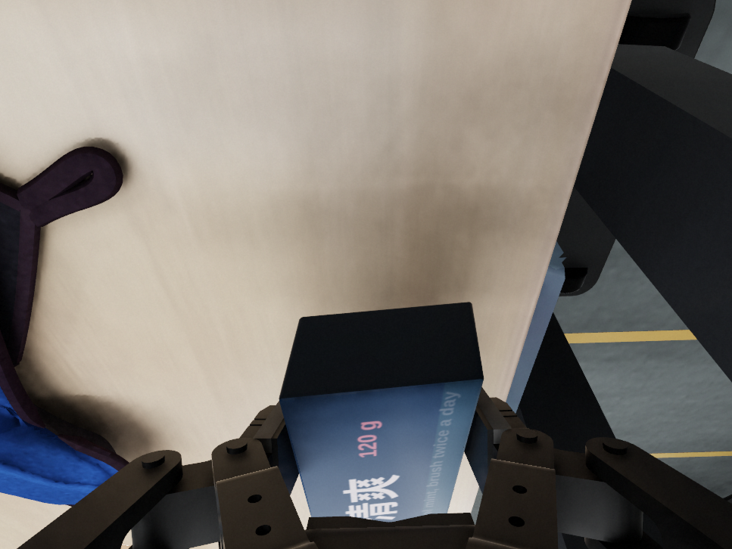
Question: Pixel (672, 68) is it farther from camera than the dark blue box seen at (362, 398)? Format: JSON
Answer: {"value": true}

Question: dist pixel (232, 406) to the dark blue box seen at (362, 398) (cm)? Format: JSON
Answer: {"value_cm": 14.5}

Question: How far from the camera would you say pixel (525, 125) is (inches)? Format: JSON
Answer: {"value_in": 5.1}

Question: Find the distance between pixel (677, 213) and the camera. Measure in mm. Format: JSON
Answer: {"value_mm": 375}

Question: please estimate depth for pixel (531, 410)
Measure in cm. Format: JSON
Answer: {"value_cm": 70.4}

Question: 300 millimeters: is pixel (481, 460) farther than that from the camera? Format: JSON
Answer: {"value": false}

